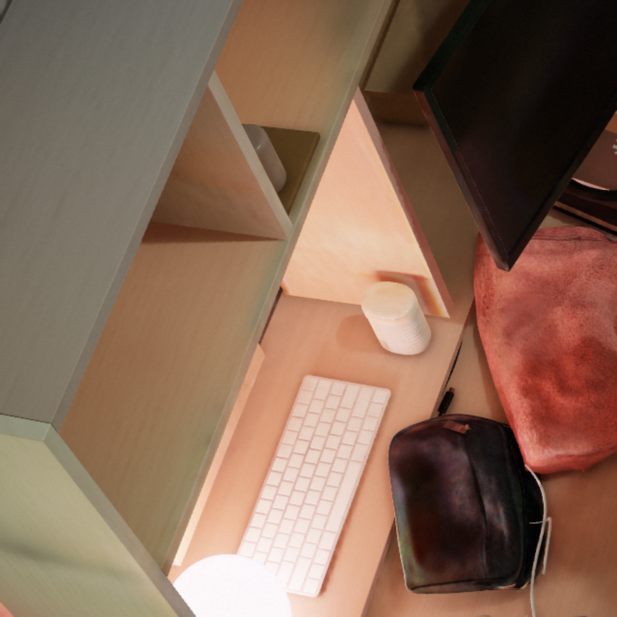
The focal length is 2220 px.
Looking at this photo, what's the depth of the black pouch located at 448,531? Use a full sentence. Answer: The z-distance from the camera to the black pouch located at 448,531 is 253 cm.
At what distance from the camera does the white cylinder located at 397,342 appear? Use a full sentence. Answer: The distance from the camera to the white cylinder located at 397,342 is 268 cm.
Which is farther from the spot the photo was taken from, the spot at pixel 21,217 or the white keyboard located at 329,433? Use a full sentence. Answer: For the spot at pixel 21,217 versus the white keyboard located at 329,433, the deeper object is the white keyboard located at 329,433.
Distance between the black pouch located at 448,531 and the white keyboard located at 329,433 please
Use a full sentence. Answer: Going straight from the black pouch located at 448,531 to the white keyboard located at 329,433 covers 22 cm.
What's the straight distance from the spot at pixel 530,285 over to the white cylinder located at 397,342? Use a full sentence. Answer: The real-world distance between the spot at pixel 530,285 and the white cylinder located at 397,342 is approximately 17 cm.
